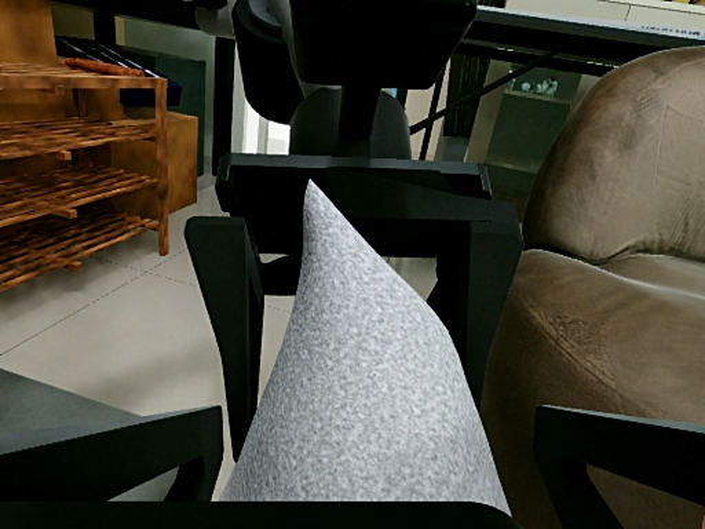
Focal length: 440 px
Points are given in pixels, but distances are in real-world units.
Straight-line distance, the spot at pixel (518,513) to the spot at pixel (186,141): 1542mm.
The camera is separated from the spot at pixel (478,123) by 1718mm.
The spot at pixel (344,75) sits 125mm from the camera.
